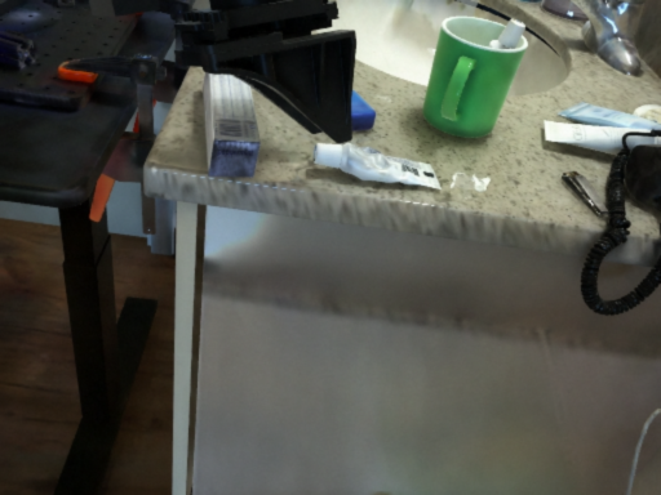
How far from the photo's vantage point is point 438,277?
0.576 m

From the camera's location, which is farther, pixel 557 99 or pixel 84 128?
pixel 557 99

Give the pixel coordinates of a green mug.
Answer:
(477, 94)

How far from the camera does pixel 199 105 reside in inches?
21.96

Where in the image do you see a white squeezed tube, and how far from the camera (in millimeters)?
(399,169), 505 millimeters

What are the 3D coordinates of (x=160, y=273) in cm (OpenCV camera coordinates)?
(-42.8, 6.7, 162.6)

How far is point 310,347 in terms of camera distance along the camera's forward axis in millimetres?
634

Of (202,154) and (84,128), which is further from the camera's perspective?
(84,128)

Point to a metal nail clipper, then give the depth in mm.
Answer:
(584, 188), 530 mm

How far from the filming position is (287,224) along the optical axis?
542 millimetres

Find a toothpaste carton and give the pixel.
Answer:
(227, 108)

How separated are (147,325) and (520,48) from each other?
108.9cm

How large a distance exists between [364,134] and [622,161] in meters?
0.228

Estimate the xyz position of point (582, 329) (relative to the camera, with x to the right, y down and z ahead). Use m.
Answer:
(0.240, 0.078, 0.614)

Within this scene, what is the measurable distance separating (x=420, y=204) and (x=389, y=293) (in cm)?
12.3

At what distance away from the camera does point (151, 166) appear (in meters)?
0.474

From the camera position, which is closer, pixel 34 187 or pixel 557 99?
pixel 34 187

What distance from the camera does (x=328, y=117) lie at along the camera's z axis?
455 millimetres

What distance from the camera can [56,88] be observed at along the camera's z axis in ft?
2.163

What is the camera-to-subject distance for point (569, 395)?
675mm

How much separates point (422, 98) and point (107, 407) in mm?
853
